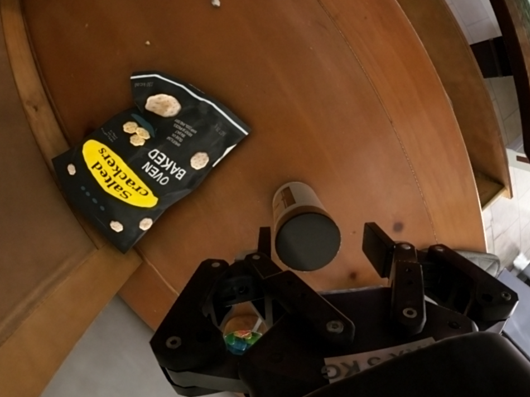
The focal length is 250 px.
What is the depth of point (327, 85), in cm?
22.1
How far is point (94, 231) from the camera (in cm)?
20.7
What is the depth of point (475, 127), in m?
0.427
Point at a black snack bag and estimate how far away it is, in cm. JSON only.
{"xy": [173, 161], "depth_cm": 19.7}
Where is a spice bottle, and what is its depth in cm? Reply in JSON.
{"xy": [282, 203], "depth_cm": 19.5}
